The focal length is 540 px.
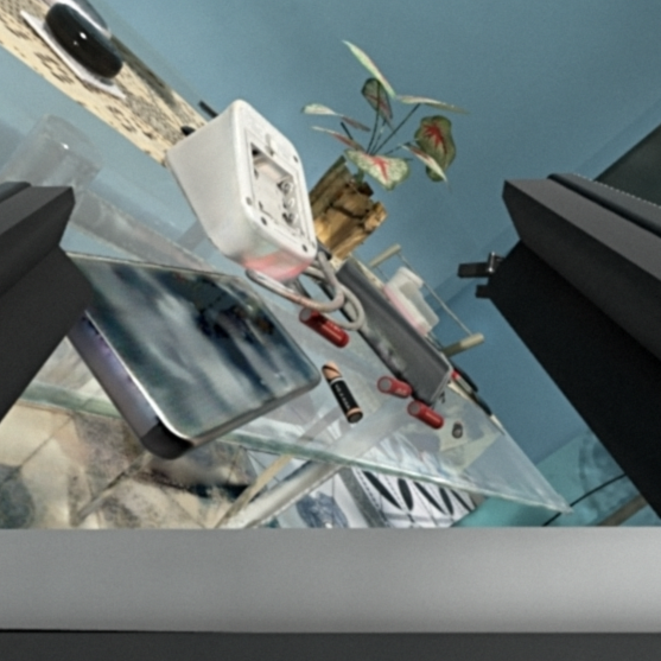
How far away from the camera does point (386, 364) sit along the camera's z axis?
20.84 inches

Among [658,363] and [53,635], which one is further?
[658,363]

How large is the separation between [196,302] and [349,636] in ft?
0.726

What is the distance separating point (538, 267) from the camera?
0.091 metres

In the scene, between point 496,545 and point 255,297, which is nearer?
point 496,545

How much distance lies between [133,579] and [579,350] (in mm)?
67

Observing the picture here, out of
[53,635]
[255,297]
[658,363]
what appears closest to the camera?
[53,635]

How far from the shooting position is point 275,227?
0.369 m

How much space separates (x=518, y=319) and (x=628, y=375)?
25mm

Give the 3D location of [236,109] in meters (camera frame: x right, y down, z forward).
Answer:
(-0.069, -0.159, 0.373)

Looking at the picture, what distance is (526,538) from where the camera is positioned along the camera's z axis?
0.087ft

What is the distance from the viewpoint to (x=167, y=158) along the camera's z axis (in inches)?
15.33

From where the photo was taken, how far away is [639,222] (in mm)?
72

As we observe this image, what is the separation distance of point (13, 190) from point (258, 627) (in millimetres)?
85

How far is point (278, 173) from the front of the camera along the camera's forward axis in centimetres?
41.7

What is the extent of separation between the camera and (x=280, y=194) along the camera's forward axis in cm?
42.2

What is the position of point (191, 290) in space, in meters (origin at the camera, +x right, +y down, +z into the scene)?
(-0.064, -0.019, 0.238)
